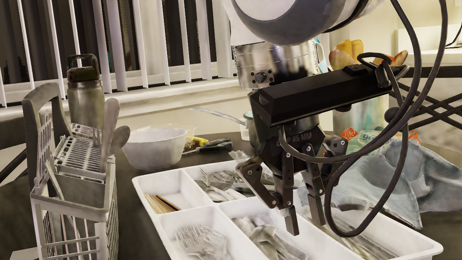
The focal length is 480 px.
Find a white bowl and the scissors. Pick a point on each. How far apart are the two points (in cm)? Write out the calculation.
White bowl: at (162, 142), depth ≈ 106.5 cm
Scissors: at (217, 144), depth ≈ 128.8 cm
Gap across the image ≈ 11.7 cm
Depth gap = 128.8 - 106.5 = 22.3 cm
Distance = √(gap across the image² + depth gap²) = √(11.7² + 22.3²) = 25.2 cm
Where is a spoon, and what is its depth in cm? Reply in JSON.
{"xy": [259, 236], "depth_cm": 66.1}
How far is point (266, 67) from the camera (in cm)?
48.3
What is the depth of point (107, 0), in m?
1.465
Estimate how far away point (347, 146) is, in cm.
55.5
